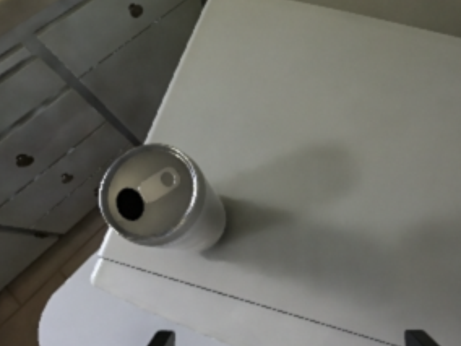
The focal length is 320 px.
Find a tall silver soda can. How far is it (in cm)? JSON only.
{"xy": [187, 213], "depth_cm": 17.2}
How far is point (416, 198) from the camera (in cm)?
32.3
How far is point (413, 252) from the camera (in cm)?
30.4
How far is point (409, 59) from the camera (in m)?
0.386
